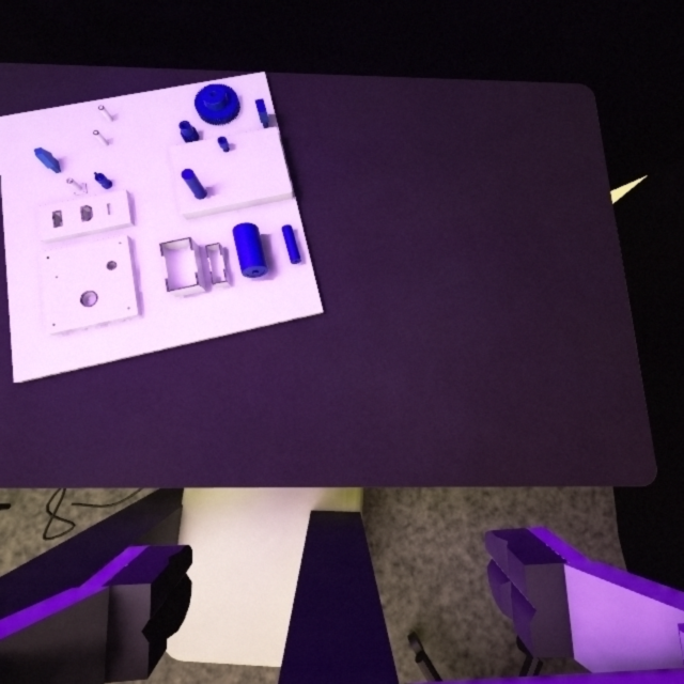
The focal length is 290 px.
(1) Is the distance from the camera to the large blue gear at pixel (224, 99) smaller than the distance from the camera to the thick blue battery at pixel (251, 257)? Format: JSON
Solution: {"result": false}
(2) How far into the scene is the spot at pixel (634, 647), counting from the camera? Answer in mm. Format: JSON
Solution: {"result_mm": 52}
(3) So how far away from us is the spot at pixel (262, 198) in this picture? Answer in mm. Format: JSON
Solution: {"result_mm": 390}
(4) What's the z-distance of the spot at pixel (405, 410) from the camera? Answer in mm. Format: JSON
Solution: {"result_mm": 368}
(5) How far into the scene is the spot at pixel (273, 46), counting from the camera? Answer in mm. Format: JSON
Solution: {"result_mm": 728}
(6) Which one is more in the foreground, the spot at pixel (671, 15) or the spot at pixel (196, 165)? Format: JSON
Solution: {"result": "spot at pixel (196, 165)"}
